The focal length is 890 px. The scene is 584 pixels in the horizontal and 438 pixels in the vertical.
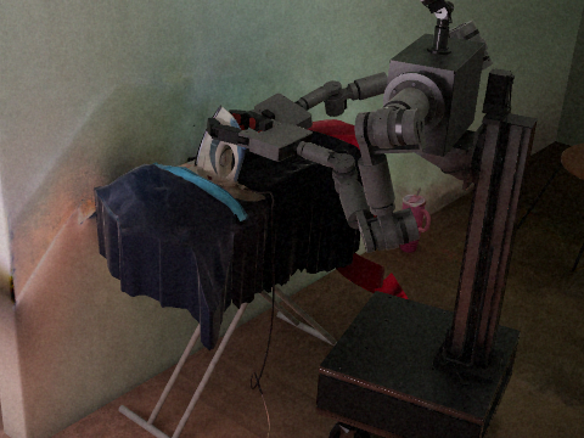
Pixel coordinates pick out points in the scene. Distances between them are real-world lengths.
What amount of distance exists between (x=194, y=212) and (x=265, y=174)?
39.1 cm

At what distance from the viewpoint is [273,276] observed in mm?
2826

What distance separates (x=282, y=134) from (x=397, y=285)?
1056mm

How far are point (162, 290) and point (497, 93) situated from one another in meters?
1.090

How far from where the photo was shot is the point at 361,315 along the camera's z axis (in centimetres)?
303.5

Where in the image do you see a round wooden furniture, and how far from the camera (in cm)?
(583,169), 410.2 cm

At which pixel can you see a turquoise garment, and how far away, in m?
[200,183], 2.660 m

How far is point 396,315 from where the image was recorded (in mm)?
3047

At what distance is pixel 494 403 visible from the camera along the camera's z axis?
112.92 inches

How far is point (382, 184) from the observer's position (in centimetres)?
225.2

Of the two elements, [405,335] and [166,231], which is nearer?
[166,231]

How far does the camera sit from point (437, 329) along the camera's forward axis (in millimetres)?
2987

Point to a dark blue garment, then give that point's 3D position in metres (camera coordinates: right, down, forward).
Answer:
(153, 246), at (-0.394, 0.078, 2.536)

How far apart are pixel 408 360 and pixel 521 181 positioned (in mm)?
697

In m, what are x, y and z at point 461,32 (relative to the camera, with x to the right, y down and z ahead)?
(0.530, -0.583, 2.798)

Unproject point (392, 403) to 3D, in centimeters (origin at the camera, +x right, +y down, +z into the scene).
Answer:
(30.3, 55.6, 270.0)

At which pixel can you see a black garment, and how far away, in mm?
(257,213), 2682 mm

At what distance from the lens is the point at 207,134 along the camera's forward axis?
8.936ft

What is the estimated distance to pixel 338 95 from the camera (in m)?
3.024

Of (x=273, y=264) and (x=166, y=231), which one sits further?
(x=273, y=264)

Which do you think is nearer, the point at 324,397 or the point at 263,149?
the point at 263,149
